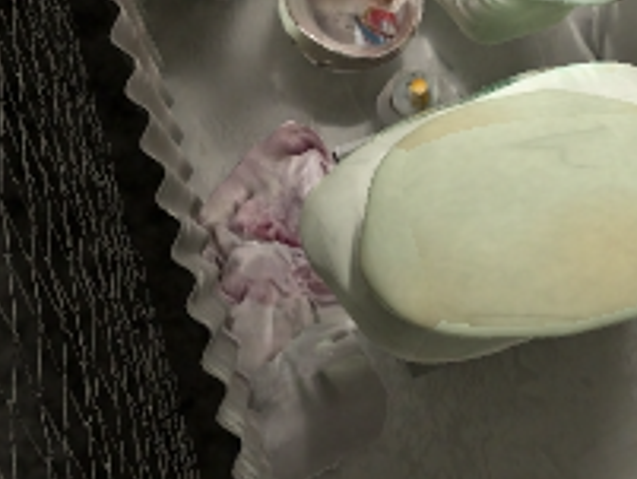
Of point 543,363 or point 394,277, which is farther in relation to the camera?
point 543,363

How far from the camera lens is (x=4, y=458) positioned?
236.4cm

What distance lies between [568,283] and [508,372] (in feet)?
2.667

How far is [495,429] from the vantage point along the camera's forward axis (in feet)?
7.936

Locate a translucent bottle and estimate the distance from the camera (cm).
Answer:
[394, 99], 216.7 cm

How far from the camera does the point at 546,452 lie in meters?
2.424

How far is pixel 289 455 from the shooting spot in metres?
2.277

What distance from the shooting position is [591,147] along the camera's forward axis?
65.40 inches

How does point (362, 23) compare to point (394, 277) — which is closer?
point (394, 277)

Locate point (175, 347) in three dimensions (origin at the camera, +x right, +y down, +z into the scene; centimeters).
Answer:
(-30.5, 23.2, 238.6)

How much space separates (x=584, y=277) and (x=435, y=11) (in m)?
0.987

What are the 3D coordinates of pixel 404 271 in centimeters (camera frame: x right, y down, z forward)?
(13.3, 4.9, 165.0)

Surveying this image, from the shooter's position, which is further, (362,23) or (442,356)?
(362,23)

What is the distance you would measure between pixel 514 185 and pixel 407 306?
9.91 inches

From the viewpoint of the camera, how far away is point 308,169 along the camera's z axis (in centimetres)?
225.7

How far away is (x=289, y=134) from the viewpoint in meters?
2.284

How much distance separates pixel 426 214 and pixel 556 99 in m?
0.285

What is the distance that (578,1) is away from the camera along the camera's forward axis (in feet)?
6.366

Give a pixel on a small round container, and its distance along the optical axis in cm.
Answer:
[334, 1], 223.7 cm
